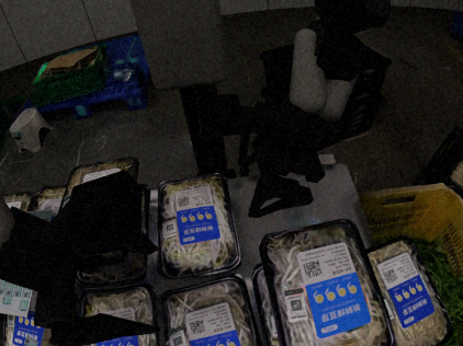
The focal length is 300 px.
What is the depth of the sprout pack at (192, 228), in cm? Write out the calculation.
Actual span ≈ 12.4 cm
Edge pixels: (157, 233), (235, 222)
Apparent span = √((235 - 157)² + (233 - 222)²) = 79 px
Distance = focal length · actual span / apparent span = 300 · 12.4 / 79 = 47.1 cm
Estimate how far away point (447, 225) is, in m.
0.681
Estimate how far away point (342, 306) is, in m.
0.257
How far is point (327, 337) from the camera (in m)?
0.239
